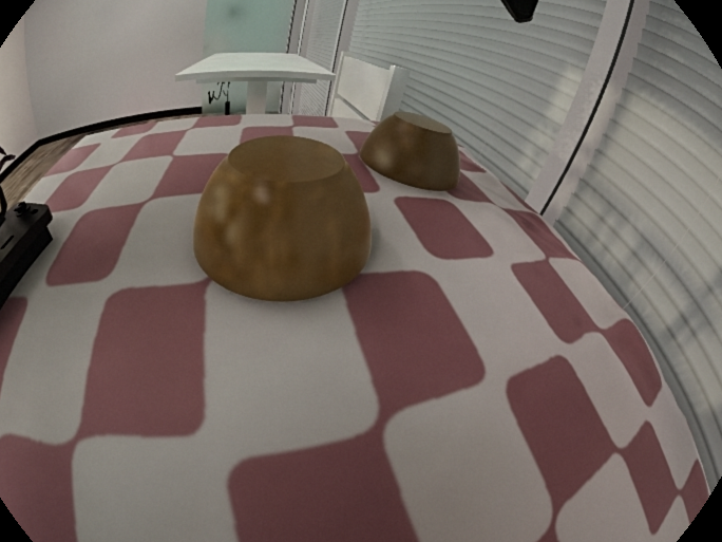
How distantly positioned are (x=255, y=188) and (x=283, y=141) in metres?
0.055

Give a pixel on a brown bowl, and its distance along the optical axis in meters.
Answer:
[422,160], 0.259 meters

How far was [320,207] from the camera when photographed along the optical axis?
0.134 metres

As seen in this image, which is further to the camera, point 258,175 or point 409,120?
point 409,120

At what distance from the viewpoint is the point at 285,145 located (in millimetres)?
157

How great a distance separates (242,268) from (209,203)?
4.0cm

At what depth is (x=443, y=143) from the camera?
10.24 inches

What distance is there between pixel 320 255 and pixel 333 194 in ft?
0.099

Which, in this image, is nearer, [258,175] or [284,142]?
[258,175]

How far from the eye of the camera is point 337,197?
14.0cm

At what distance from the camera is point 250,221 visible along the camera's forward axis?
0.412 feet

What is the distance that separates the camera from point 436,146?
0.257 meters

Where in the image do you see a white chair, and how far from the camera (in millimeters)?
[377,94], 512 millimeters

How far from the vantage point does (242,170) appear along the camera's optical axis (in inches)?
4.98

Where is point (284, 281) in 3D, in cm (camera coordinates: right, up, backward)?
(-3.7, -0.5, -13.8)

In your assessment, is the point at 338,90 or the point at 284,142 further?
the point at 338,90

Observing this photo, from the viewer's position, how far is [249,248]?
0.129 meters

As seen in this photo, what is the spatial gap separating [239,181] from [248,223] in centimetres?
2.2

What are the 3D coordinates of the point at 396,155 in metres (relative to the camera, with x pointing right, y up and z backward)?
(0.034, 0.111, -0.263)
